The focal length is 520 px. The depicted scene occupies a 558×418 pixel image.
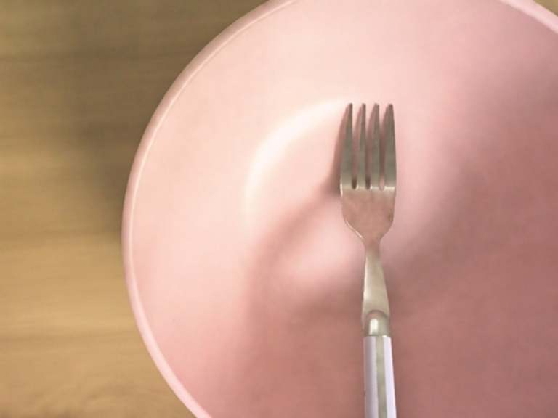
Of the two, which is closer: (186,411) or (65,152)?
(65,152)

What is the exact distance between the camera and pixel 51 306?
0.29 metres

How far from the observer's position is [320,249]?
0.898 ft

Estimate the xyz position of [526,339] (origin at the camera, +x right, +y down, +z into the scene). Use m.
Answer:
(0.113, 0.060, 0.235)

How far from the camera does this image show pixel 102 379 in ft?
0.97

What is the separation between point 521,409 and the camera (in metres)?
0.22

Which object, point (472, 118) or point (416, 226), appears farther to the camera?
point (416, 226)

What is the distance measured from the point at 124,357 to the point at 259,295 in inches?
3.59

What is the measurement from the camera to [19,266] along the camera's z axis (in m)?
0.28

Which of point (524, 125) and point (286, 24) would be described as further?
point (524, 125)

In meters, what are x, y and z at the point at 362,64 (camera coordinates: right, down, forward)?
(0.039, -0.067, 0.241)

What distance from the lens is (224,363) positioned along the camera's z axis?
0.23 m

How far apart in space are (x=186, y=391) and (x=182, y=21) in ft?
0.58

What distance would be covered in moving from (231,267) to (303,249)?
40 millimetres

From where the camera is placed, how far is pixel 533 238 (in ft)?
0.80

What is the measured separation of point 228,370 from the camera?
23.2 cm

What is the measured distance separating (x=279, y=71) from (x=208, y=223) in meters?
0.08
